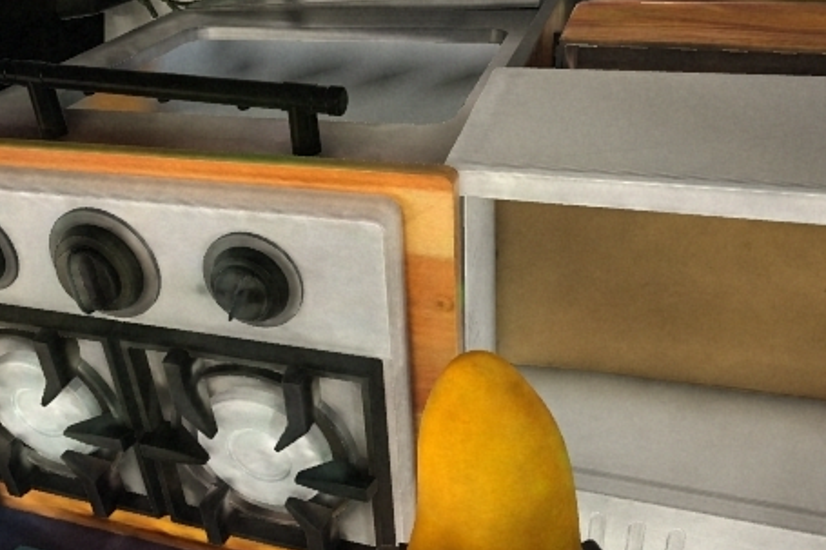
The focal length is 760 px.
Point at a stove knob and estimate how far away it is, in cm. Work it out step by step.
Pixel: (117, 273)
Edges: (66, 230), (128, 306)
Size in the image = sqrt((128 - 66)^2 + (306 - 230)^2) = 98 px
True size ≈ 4.6 cm
Depth = focal length * true size / size in the image = 760 * 4.6 / 98 = 35.7 cm
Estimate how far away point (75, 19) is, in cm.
91.7
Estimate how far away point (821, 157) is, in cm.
30.6
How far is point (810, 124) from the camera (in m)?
0.337
